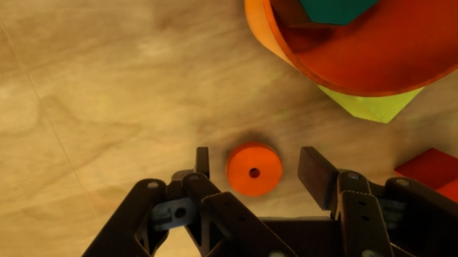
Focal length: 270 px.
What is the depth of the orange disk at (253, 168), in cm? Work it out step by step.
Actual span ≈ 3.6 cm
Edges: (230, 184), (276, 153)
Apparent span = √((276 − 230)² + (184 − 153)²) = 55 px
Distance = focal length × actual span / apparent span = 270 × 3.6 / 55 = 17.7 cm
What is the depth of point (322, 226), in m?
0.09
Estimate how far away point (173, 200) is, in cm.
11.6
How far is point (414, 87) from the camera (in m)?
0.08
